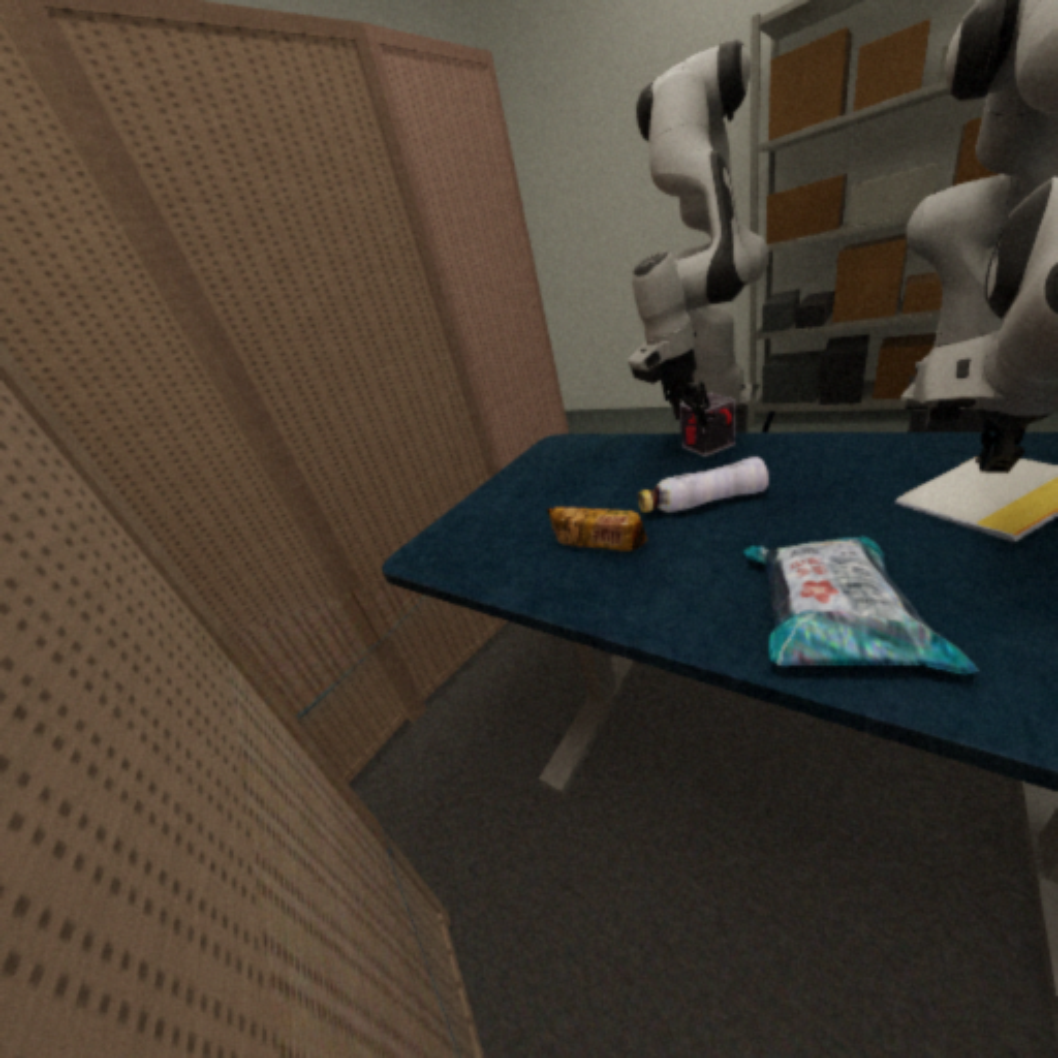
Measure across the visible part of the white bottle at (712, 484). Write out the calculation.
Physical span ≈ 20.0 cm
Edges: (652, 499), (766, 472)
Span in pixels = sqrt((766 - 652)^2 + (499 - 472)^2) = 117 px
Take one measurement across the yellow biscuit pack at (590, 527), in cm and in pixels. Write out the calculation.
Physical span ≈ 16.1 cm
Edges: (551, 524), (644, 532)
Span in pixels = sqrt((644 - 551)^2 + (532 - 524)^2) = 93 px
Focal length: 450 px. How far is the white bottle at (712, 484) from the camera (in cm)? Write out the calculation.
Distance from the camera = focal length * physical span / span in pixels = 450 * 20.0 / 117 = 76.9 cm
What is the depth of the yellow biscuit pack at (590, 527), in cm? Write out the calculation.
Distance from the camera = focal length * physical span / span in pixels = 450 * 16.1 / 93 = 77.9 cm
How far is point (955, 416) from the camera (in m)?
0.503
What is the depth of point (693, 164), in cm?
82.8
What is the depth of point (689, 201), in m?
1.019
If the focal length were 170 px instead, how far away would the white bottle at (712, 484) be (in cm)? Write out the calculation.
Distance from the camera = focal length * physical span / span in pixels = 170 * 20.0 / 117 = 29.1 cm
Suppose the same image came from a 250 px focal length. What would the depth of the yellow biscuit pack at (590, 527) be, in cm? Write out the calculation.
Distance from the camera = focal length * physical span / span in pixels = 250 * 16.1 / 93 = 43.3 cm
